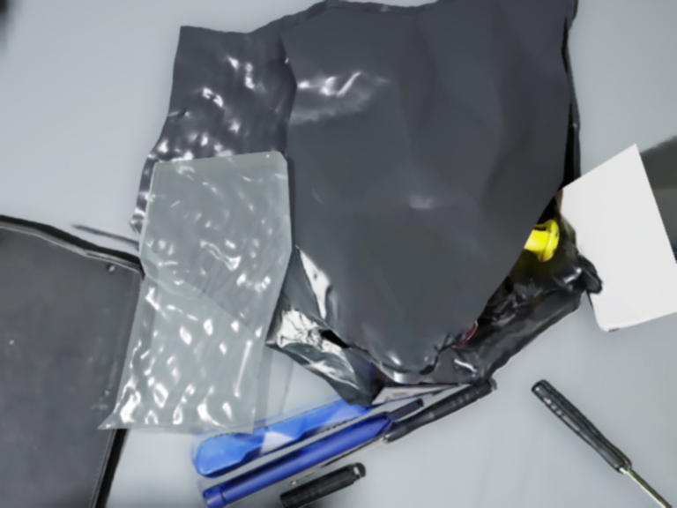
[request] what depth is the spot at pixel (327, 0) at
A. 80.5 centimetres B. 41.7 centimetres C. 155.5 centimetres D. 300.3 centimetres
[reply] B
[request] What's the camera's distance to the small black screwdriver located at (544, 396)?
A. 74.4 centimetres B. 21.6 centimetres C. 40.1 centimetres
[reply] C
[request] how far away is the short black handle located at (351, 474) from the camera in this shot
A. 19.7 centimetres B. 38.8 centimetres C. 10.0 centimetres
[reply] B
